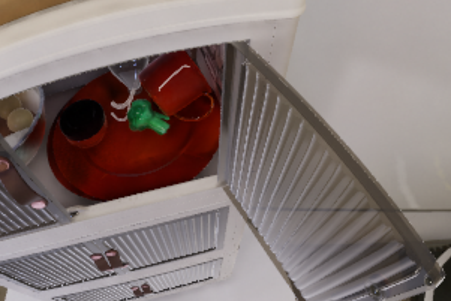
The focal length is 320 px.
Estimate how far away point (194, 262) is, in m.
0.642
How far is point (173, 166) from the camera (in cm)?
41.3
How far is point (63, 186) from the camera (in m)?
0.414
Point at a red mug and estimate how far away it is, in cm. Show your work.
Pixel: (171, 83)
Opposite edges: (157, 105), (202, 73)
Span in pixels = sqrt((202 - 157)^2 + (105 - 73)^2) = 55 px
Real span ≈ 7.1 cm
Depth = focal length * real span / span in pixels = 320 * 7.1 / 55 = 41.3 cm
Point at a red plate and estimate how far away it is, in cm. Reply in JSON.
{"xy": [51, 163], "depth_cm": 41.3}
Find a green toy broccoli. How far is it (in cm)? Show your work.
Pixel: (141, 122)
Opposite edges: (127, 113), (168, 119)
Span in pixels = sqrt((168 - 127)^2 + (119 - 113)^2) = 41 px
Real span ≈ 5.7 cm
Depth = focal length * real span / span in pixels = 320 * 5.7 / 41 = 44.5 cm
